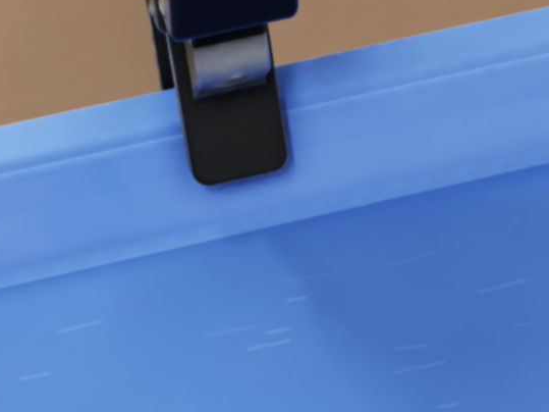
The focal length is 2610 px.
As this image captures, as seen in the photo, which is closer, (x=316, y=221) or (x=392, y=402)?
(x=392, y=402)

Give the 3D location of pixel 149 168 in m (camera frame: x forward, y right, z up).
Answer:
(0.580, -0.028, 0.008)

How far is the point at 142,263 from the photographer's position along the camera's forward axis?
0.581m

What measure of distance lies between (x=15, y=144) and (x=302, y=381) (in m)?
0.084

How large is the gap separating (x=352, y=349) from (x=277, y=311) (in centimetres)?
2.0

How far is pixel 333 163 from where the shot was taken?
0.589m

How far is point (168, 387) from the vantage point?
553 mm

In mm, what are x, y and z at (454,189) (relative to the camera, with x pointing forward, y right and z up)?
(593, 41, 4)

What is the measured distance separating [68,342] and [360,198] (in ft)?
0.251

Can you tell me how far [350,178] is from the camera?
23.28 inches

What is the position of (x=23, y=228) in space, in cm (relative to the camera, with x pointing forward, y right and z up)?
(57.8, -5.5, -0.5)

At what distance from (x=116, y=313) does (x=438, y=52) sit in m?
0.095

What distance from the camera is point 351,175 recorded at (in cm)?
59.1

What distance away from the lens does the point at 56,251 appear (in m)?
0.581

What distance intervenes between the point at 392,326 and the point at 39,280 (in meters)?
0.080

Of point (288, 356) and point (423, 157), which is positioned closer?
point (288, 356)

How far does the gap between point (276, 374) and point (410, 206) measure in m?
0.059

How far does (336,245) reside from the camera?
58.2 centimetres

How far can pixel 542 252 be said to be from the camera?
0.577 meters

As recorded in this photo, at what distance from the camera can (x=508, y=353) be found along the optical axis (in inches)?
21.84
